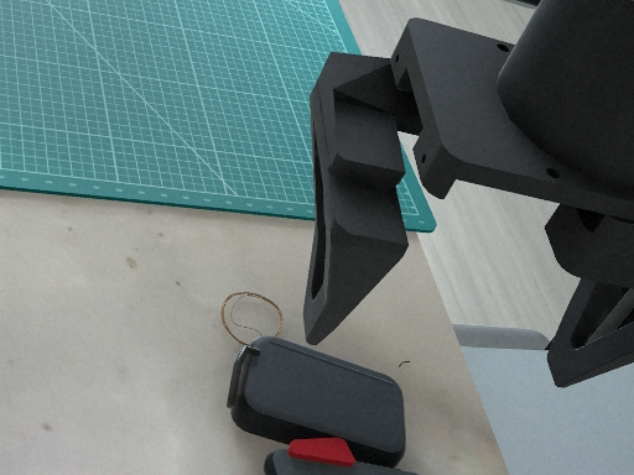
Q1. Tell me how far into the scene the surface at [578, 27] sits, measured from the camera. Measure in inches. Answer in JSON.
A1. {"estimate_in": 9.9}

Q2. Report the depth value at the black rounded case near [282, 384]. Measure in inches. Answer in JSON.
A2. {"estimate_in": 15.0}

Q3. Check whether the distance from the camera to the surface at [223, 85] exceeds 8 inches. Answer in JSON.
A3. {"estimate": true}

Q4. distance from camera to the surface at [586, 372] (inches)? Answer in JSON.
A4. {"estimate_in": 13.5}

